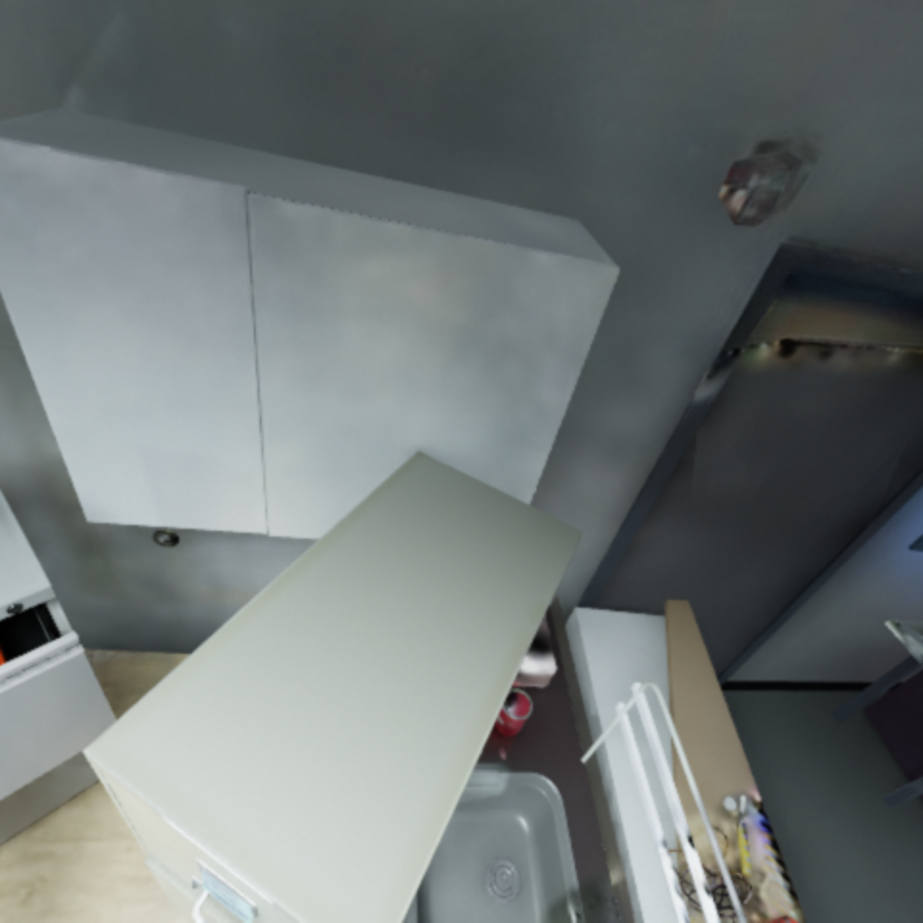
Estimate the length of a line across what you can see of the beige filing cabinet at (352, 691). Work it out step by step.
Physical size: about 38.9 cm
Opposite edges: (262, 590), (455, 806)
Apparent size = sqrt((455 - 262)^2 + (806 - 590)^2) = 290 px
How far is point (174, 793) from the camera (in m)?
0.542
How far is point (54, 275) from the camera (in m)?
0.798
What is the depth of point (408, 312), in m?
0.893
